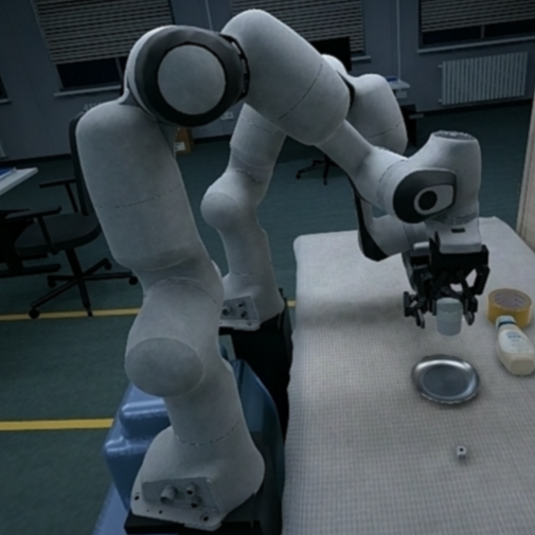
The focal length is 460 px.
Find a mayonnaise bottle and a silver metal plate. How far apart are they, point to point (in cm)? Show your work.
Mayonnaise bottle: pixel (518, 356), depth ~ 93.7 cm
Silver metal plate: pixel (444, 375), depth ~ 97.1 cm
Difference across the image ~ 14.9 cm
Depth difference = 97.1 - 93.7 = 3.4 cm
Total distance = sqrt(difference across the image**2 + depth difference**2) = sqrt(14.9**2 + 3.4**2) = 15.3 cm
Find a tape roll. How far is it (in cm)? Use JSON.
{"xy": [514, 306], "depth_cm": 114.4}
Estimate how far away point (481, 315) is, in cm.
114.3
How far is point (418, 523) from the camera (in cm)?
70.3
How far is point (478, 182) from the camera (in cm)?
74.7
